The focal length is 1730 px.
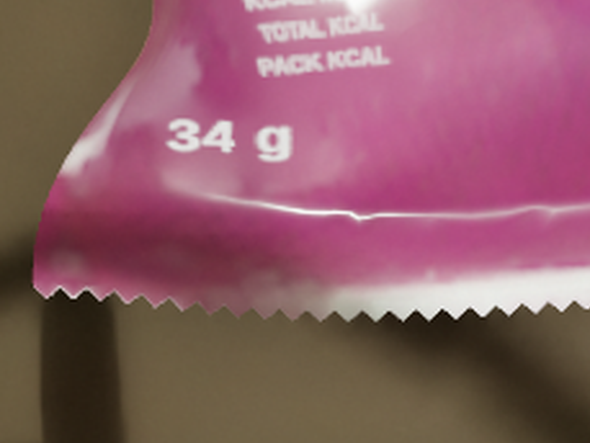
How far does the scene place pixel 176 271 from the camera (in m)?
0.14

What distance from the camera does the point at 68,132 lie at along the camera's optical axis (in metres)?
0.19

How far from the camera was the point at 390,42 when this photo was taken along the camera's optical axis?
13.2 cm

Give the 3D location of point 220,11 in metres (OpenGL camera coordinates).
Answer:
(-0.006, 0.016, -0.135)

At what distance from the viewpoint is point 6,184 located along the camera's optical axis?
0.621ft

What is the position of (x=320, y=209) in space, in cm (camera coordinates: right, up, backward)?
(0.2, 0.1, -13.7)

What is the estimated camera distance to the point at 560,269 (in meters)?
0.13

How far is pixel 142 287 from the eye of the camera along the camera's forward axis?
0.445ft

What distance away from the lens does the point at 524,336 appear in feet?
0.58

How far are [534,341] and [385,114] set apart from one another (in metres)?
0.05

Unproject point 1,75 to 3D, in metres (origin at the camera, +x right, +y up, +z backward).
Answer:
(-0.031, 0.015, -0.187)

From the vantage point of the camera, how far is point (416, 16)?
5.20 inches

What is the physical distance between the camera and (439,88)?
0.13 meters
